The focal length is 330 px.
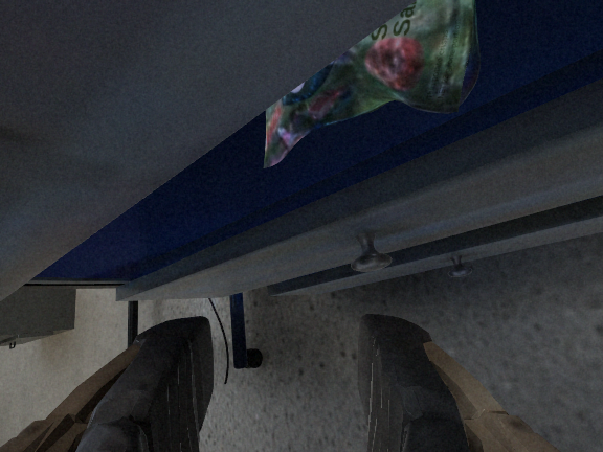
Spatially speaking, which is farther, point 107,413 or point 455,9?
point 455,9

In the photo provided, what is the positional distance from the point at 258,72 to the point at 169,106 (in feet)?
0.082

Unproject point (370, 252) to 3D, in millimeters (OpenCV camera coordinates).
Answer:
(49, 19, 235)

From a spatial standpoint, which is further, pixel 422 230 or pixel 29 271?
pixel 422 230

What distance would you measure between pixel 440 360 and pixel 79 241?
0.178m

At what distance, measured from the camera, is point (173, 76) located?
75 millimetres

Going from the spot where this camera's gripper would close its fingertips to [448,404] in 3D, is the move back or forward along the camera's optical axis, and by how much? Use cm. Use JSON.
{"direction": "back", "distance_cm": 4.3}

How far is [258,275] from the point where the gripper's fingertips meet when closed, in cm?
26.1

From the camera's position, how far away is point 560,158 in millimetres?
159

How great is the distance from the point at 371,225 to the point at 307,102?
13.4 centimetres

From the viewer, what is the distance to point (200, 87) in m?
0.080

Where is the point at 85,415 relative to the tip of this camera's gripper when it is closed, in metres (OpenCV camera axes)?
(-0.031, -0.007, -0.041)

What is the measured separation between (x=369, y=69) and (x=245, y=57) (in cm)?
21.3

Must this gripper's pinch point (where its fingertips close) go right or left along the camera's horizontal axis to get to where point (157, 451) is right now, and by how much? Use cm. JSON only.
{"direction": "left", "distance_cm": 1.9}

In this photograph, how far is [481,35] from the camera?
26.9 centimetres

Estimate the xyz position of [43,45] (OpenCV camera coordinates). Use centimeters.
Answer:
(-5.0, -3.5, 6.2)

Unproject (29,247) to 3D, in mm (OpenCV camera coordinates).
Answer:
(-141, 11, 168)

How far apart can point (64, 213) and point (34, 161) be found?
0.045 meters

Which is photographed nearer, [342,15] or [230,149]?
[342,15]

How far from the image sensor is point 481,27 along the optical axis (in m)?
0.270

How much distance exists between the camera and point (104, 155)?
10.0 cm

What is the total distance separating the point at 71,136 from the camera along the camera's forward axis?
89 mm

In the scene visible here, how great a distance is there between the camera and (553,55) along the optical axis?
23.6cm

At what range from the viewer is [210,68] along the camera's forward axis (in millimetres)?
75

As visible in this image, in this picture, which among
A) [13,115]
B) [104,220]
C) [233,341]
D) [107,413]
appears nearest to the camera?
[107,413]

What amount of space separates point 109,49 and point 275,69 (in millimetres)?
35

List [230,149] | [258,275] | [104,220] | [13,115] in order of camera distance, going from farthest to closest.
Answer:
[230,149] → [258,275] → [104,220] → [13,115]
